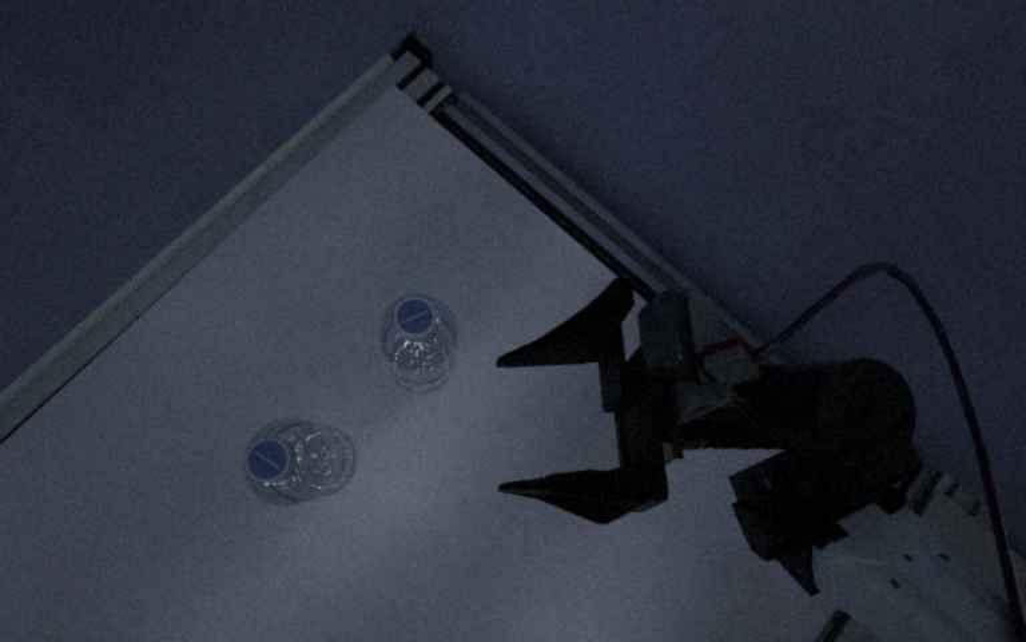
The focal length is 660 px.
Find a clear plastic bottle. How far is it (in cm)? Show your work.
Position in the image: (337, 458)
Opposite edges: (284, 416), (310, 501)
Apparent span = √((310 − 284)² + (501 − 416)²) = 89 px
True span ≈ 6.5 cm
Distance from the camera = focal length × true span / apparent span = 660 × 6.5 / 89 = 48.2 cm
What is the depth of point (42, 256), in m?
0.53
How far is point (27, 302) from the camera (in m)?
0.56
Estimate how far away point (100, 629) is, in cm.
58.1
